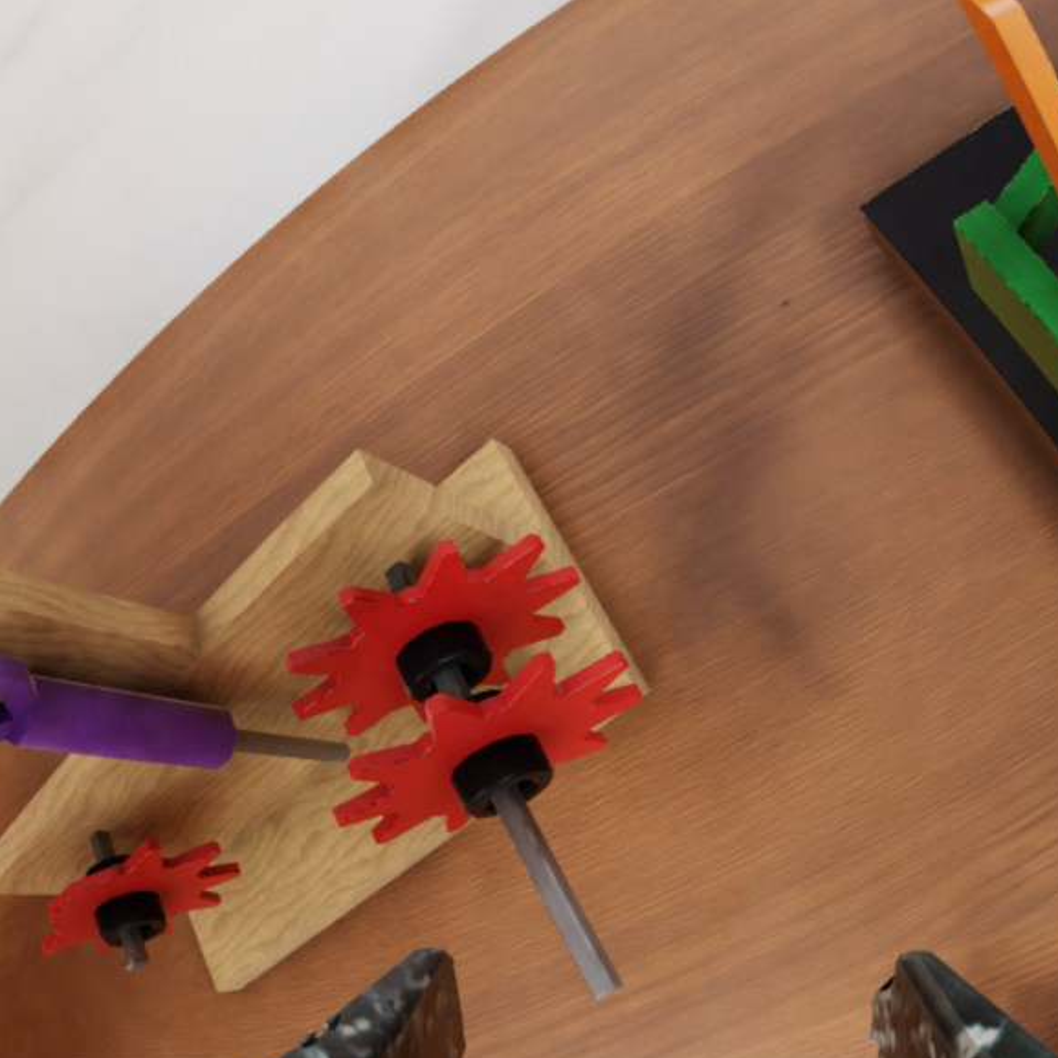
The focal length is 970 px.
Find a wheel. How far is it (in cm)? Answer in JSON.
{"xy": [424, 772], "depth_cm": 21.9}
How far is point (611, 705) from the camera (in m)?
0.244
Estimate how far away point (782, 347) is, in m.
0.303
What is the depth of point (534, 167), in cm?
36.5
